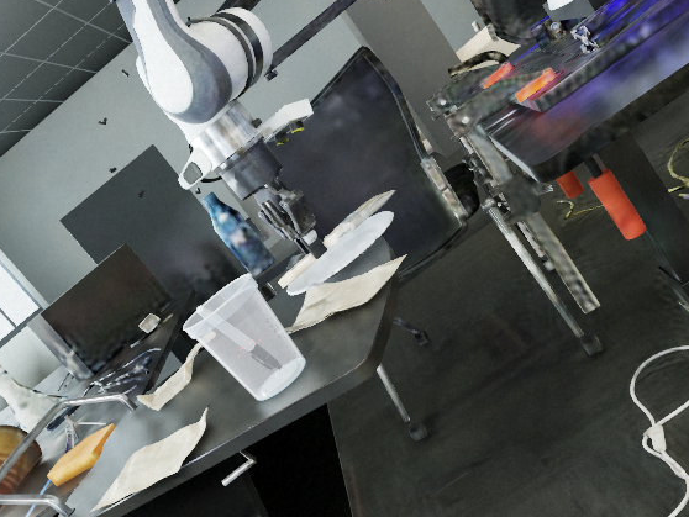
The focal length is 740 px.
[request] what depth is the clear cup seen at (x=227, y=336) at
[reply] 750 mm.
[request] the clear cup seen at (x=227, y=336) broader than 40 mm
(yes/no)
[reply] Yes.
